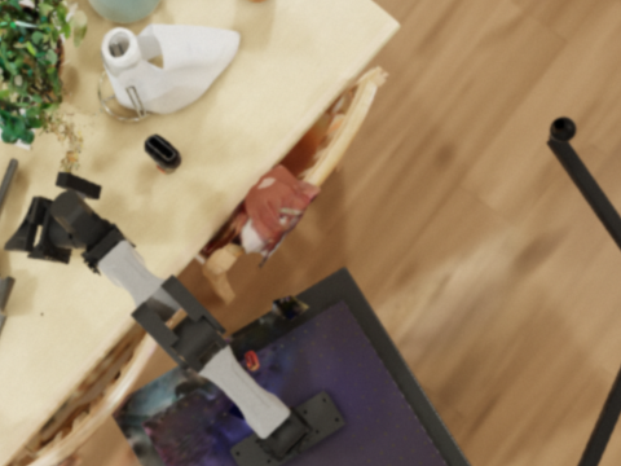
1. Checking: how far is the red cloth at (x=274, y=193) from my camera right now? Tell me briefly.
2.1 m.
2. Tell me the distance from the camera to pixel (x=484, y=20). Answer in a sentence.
Pixel (x=484, y=20) sits about 3.0 m away.
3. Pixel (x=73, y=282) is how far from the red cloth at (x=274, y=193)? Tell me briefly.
Straight line: 0.4 m.
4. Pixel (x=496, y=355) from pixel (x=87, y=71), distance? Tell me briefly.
About 1.3 m, straight-line.
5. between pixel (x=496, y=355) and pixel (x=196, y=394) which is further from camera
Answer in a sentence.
It would be pixel (x=496, y=355).
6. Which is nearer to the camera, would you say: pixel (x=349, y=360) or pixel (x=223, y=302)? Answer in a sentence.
Pretty sure it's pixel (x=349, y=360).
